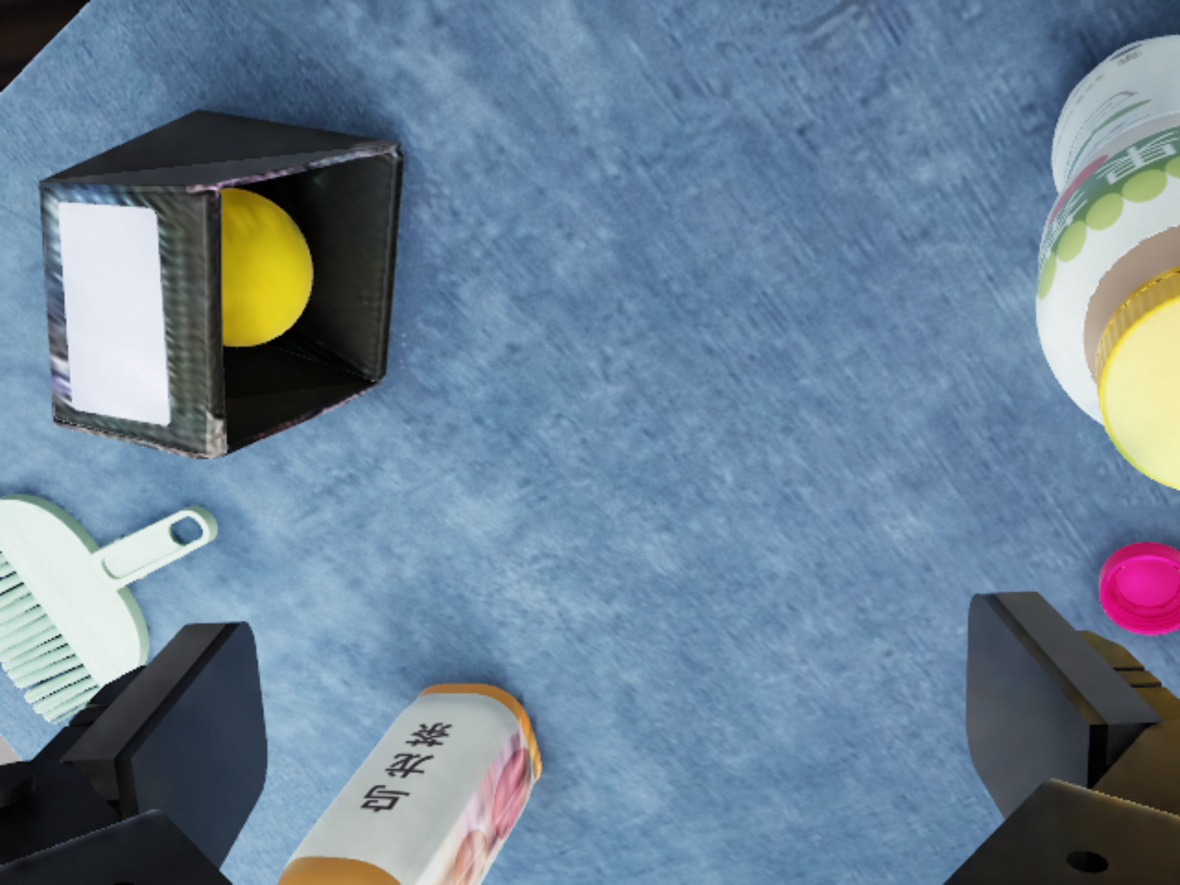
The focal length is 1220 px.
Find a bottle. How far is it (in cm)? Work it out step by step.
Pixel: (467, 786)
Endpoints: (361, 764), (491, 864)
Size in pixels = sqrt((491 - 361)^2 + (864 - 764)^2) = 164 px
Physical size ≈ 7.1 cm
Depth = focal length * physical size / size in pixels = 1220 * 7.1 / 164 = 52.8 cm
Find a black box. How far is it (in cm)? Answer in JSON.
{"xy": [146, 275], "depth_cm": 41.2}
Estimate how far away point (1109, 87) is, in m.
0.35
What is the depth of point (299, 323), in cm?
52.3
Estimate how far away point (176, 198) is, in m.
0.40
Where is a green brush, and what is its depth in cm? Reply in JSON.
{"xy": [93, 629], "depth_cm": 64.8}
